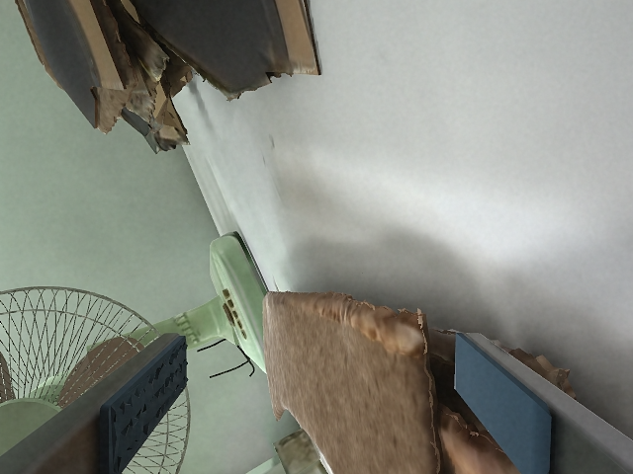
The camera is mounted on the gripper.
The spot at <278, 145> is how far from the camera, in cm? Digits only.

29.7

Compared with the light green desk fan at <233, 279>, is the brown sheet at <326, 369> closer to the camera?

Yes.

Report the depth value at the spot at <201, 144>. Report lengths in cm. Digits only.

66.5

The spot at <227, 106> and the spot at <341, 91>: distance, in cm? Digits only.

23.8

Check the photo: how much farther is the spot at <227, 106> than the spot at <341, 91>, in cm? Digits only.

20.8

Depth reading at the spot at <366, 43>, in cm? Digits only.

15.2

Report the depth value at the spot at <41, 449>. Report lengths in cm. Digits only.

7.2

